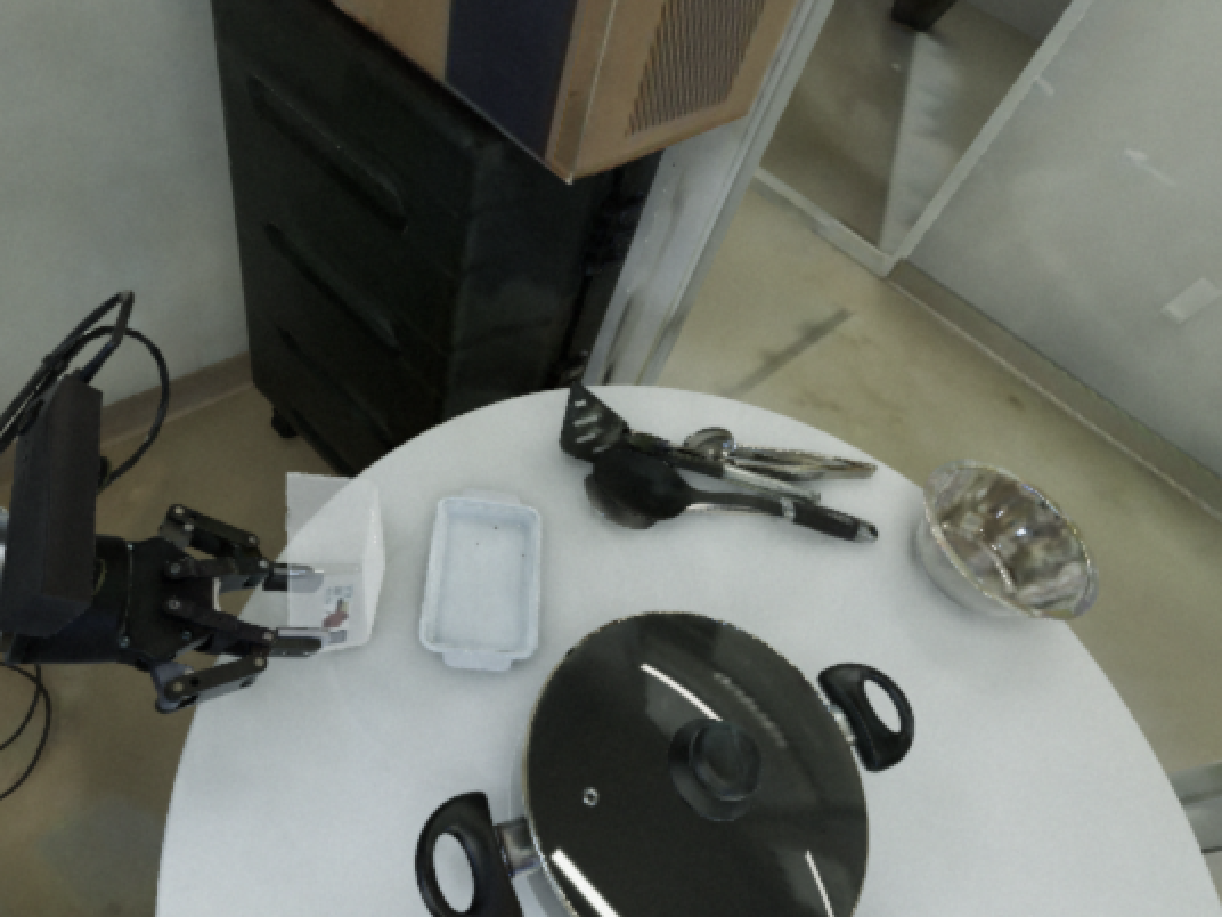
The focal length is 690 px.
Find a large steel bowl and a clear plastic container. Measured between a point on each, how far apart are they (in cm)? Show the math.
Large steel bowl: pixel (965, 525), depth ≈ 81.7 cm
Clear plastic container: pixel (329, 594), depth ≈ 47.7 cm
Offset in the image plane ≈ 63.9 cm
Depth offset = 81.7 - 47.7 = 34.0 cm
Straight-line distance = √(offset in the image plane² + depth offset²) = √(63.9² + 34.0²) = 72.4 cm
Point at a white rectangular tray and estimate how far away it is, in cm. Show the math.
Position in the image: (502, 601)
Opposite edges: (426, 576), (540, 582)
Size in pixels = √((540 - 426)² + (582 - 576)²) = 114 px
Real size ≈ 10.0 cm
Distance from the camera = focal length × real size / size in pixels = 690 × 10.0 / 114 = 60.5 cm
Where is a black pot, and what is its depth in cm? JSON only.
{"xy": [504, 840], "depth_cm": 42.4}
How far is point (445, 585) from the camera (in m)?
0.619
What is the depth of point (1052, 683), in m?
0.723
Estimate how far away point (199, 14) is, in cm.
102.8
